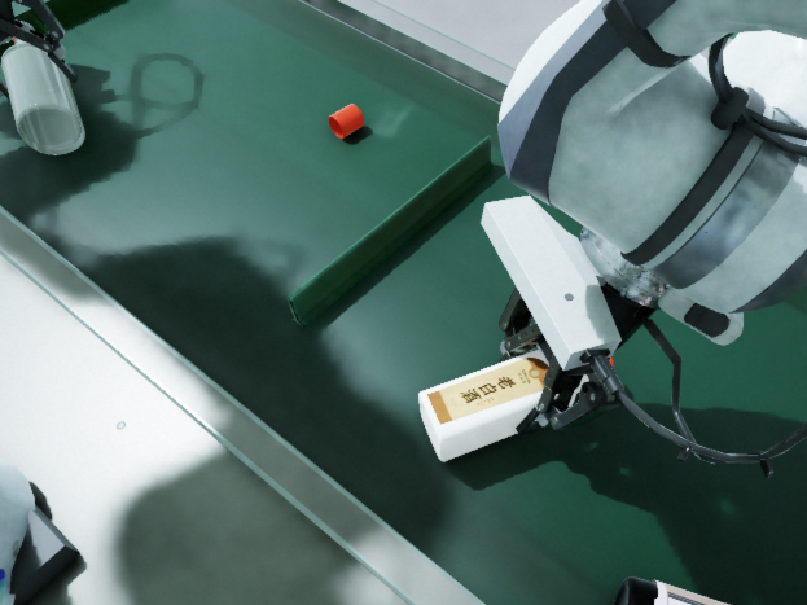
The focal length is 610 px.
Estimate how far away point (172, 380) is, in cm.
55.8
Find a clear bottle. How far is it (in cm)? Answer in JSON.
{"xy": [42, 91], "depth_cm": 70.2}
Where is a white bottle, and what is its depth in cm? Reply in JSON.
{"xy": [499, 400], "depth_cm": 52.0}
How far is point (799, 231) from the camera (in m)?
0.27
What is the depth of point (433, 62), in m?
0.85
